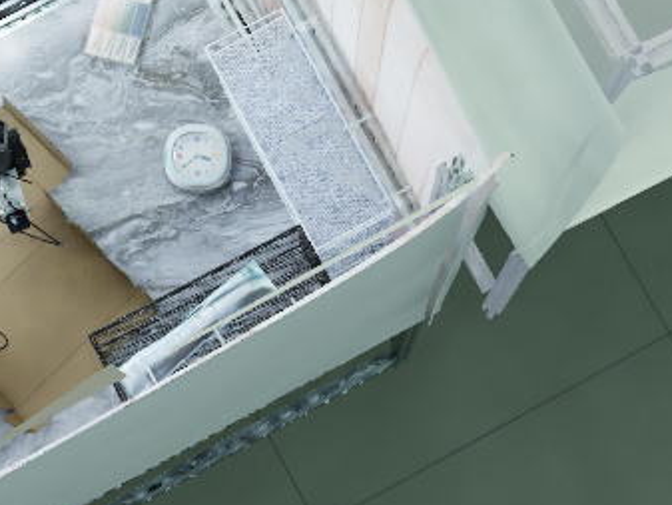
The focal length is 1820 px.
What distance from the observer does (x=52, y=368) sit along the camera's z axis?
2831mm

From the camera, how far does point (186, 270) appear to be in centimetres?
286.5

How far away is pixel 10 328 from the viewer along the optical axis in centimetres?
283.9

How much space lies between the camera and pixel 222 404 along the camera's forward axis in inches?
98.55

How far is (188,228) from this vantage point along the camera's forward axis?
2.878m

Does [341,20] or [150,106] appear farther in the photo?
[150,106]

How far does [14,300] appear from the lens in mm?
2846

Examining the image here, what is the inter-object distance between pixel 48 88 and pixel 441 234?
0.997 meters

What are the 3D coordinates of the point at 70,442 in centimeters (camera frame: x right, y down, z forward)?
(-28.8, 20.6, 197.0)

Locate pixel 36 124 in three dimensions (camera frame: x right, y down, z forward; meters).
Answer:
(-0.477, -0.203, 2.904)

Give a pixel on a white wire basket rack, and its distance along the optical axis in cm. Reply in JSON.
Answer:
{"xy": [389, 214], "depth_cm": 249.2}

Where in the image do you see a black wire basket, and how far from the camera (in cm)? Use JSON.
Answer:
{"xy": [276, 260], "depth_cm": 261.2}

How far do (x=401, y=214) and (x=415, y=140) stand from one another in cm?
20.5

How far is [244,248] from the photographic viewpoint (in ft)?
9.425

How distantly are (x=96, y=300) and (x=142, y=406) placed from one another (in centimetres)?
86.0

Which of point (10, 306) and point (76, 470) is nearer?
point (76, 470)

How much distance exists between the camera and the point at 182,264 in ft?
9.406

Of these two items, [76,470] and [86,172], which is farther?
[86,172]

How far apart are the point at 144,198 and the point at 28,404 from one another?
14.58 inches
